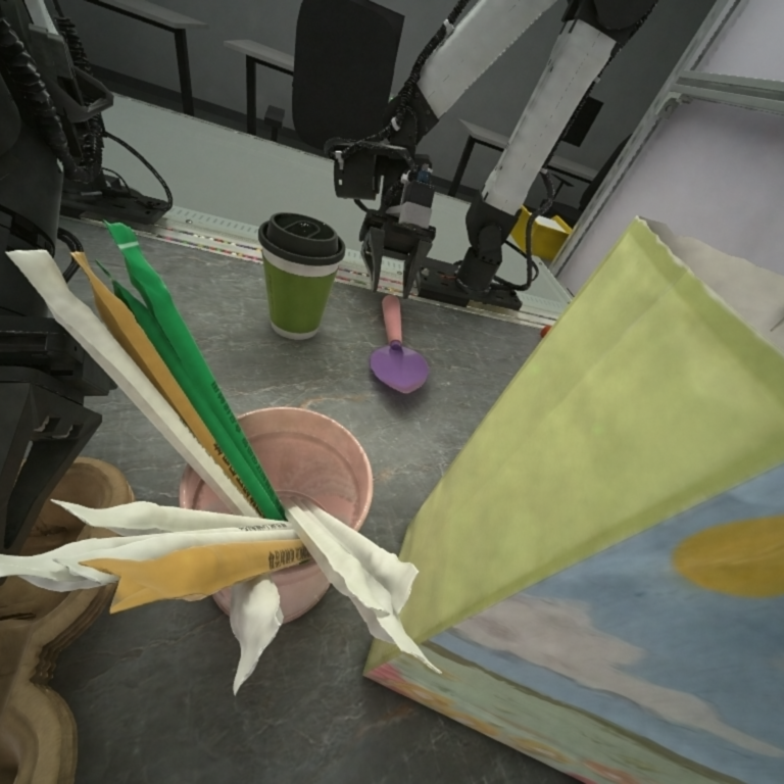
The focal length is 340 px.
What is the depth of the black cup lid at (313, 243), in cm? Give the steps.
Physical size ~ 9.1 cm
Edges: (260, 225), (344, 254)
Size in pixels = sqrt((344 - 260)**2 + (254 - 225)**2) = 89 px
Depth = focal length * physical size / size in pixels = 340 * 9.1 / 89 = 34.8 cm
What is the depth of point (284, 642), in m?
0.23
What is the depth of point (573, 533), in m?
0.08
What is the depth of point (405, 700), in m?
0.22
